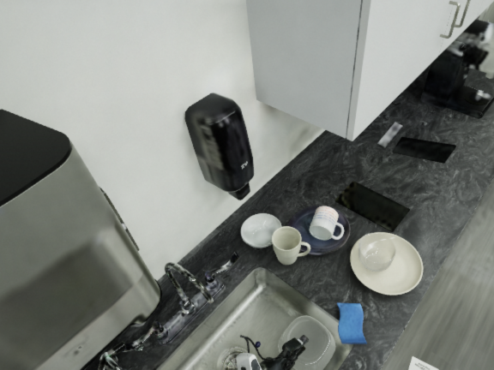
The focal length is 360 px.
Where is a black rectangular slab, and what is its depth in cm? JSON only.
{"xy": [387, 219], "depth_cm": 129.9}
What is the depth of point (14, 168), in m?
0.46
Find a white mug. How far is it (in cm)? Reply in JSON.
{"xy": [329, 215], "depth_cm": 122.5}
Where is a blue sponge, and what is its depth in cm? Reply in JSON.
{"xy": [353, 334], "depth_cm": 100.9}
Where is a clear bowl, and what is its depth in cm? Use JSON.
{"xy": [370, 253], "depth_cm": 119.6}
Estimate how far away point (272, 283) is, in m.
1.25
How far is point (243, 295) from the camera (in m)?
1.23
